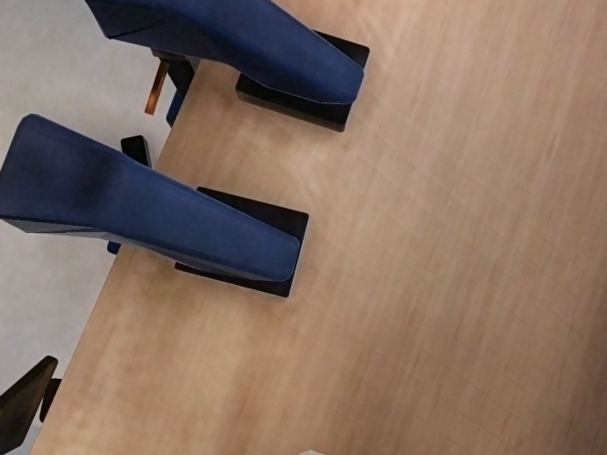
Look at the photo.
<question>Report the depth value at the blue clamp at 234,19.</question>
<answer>about 15.1 centimetres</answer>
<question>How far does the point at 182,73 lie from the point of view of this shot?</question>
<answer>about 20.9 centimetres</answer>
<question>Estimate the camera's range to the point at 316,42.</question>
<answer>about 16.2 centimetres</answer>
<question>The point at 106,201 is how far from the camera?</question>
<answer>about 13.8 centimetres</answer>
